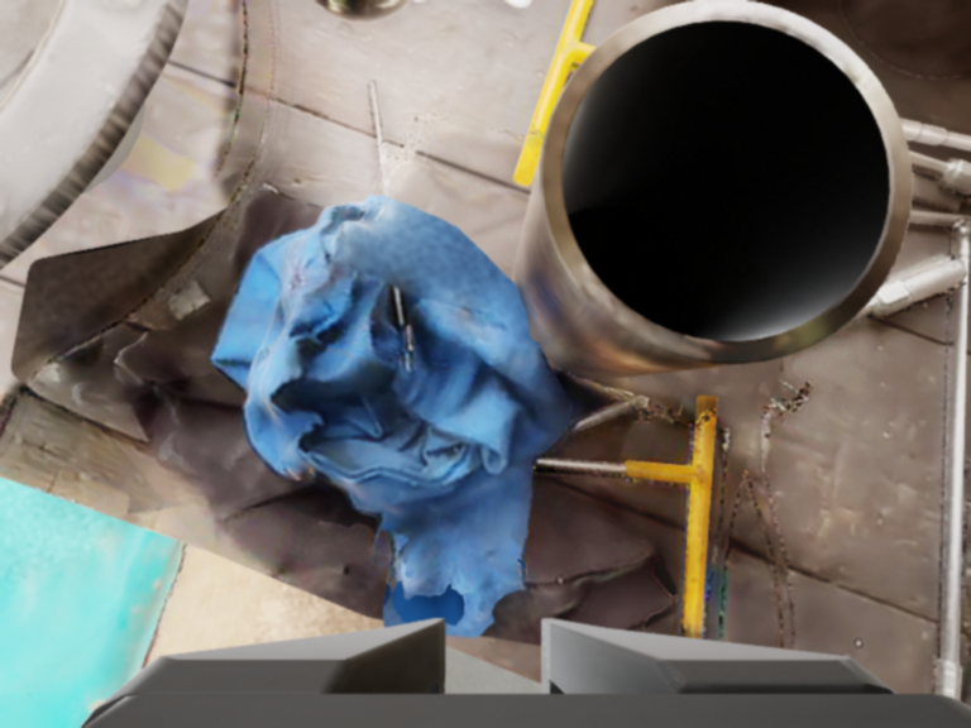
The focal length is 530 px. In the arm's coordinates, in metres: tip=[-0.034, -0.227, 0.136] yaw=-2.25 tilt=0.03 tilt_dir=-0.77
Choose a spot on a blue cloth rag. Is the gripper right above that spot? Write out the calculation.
Blue cloth rag: pixel (314, 307)
Going straight down, the gripper lands at: (488, 509)
Error right in the image ≈ -0.065 m
Error up in the image ≈ 0.087 m
Image right, in the arm's axes = (cos(yaw), sin(yaw)) = (cos(-2.25), sin(-2.25)) = (-0.628, -0.778)
Image up, in the arm's axes = (-sin(yaw), cos(yaw)) = (0.778, -0.628)
Move = error right × image right + error up × image up = -0.065 × (-0.628, -0.778) + 0.087 × (0.778, -0.628) = (0.109, -0.004) m
New position = tip + move = (-0.034, -0.227) + (0.109, -0.004) = (0.075, -0.231) m
Distance to move = √(0.109² + (-0.004)²) = 0.109 m
Lined up (within 0.02 m)? 0.109 ≥ 0.02, so no
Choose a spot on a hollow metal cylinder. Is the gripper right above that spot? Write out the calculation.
Hollow metal cylinder: pixel (656, 218)
Going straight down, the gripper lands at: (488, 509)
Error right in the image ≈ 0.084 m
Error up in the image ≈ 0.144 m
Image right, in the arm's axes = (cos(yaw), sin(yaw)) = (cos(-2.25), sin(-2.25)) = (-0.628, -0.778)
Image up, in the arm's axes = (-sin(yaw), cos(yaw)) = (0.778, -0.628)
Move = error right × image right + error up × image up = 0.084 × (-0.628, -0.778) + 0.144 × (0.778, -0.628) = (0.059, -0.156) m
New position = tip + move = (-0.034, -0.227) + (0.059, -0.156) = (0.025, -0.383) m
Distance to move = √(0.059² + (-0.156)²) = 0.167 m
Lined up (within 0.02 m)? 0.167 ≥ 0.02, so no
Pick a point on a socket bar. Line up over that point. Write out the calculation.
Socket bar: pixel (943, 279)
Going straight down, the gripper lands at: (488, 509)
Error right in the image ≈ 0.225 m
Error up in the image ≈ 0.112 m
Image right, in the arm's axes = (cos(yaw), sin(yaw)) = (cos(-2.25), sin(-2.25)) = (-0.628, -0.778)
Image up, in the arm's axes = (-sin(yaw), cos(yaw)) = (0.778, -0.628)
Move = error right × image right + error up × image up = 0.225 × (-0.628, -0.778) + 0.112 × (0.778, -0.628) = (-0.054, -0.245) m
New position = tip + move = (-0.034, -0.227) + (-0.054, -0.245) = (-0.088, -0.472) m
Distance to move = √((-0.054)² + (-0.245)²) = 0.251 m
Lined up to begin with (within 0.02 m)? 0.251 ≥ 0.02, so no
